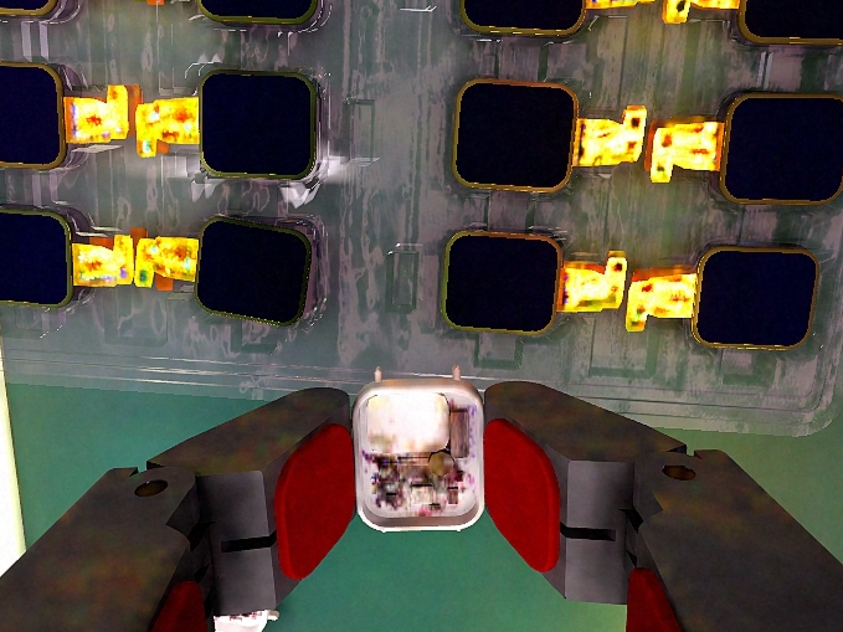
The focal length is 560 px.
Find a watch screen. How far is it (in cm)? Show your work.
Position in the image: (20, 117)
Edges: (34, 168), (39, 63)
Span in the image = √((39 - 34)² + (168 - 63)²) = 105 px
Physical span ≈ 3.5 cm
Depth = focal length × physical span / span in the image = 560 × 3.5 / 105 = 18.7 cm
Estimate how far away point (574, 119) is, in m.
0.183
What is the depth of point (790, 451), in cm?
21.4
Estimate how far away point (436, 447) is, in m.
0.158
